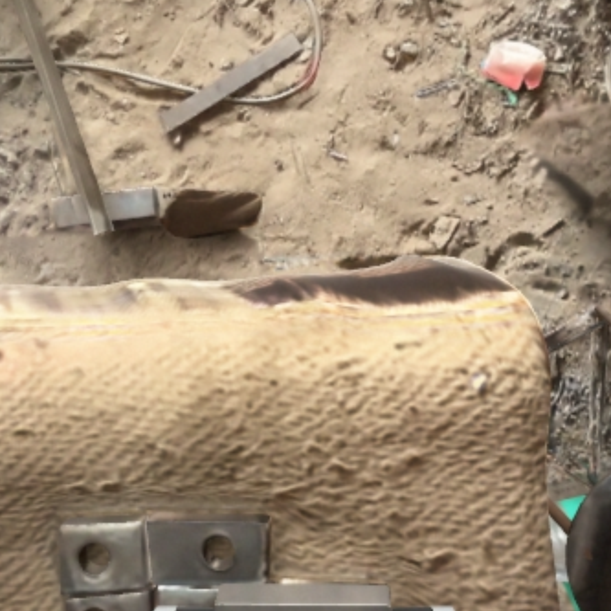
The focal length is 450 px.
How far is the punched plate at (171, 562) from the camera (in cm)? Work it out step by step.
Physical size ≈ 4.4 cm
Edges: (149, 548), (271, 548)
Size in the image = 271 − 149 = 122 px
Distance = focal length × physical size ÷ size in the image = 450 × 4.4 ÷ 122 = 16.2 cm
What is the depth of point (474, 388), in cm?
15.1
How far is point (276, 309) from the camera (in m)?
0.17
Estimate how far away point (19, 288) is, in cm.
21.8
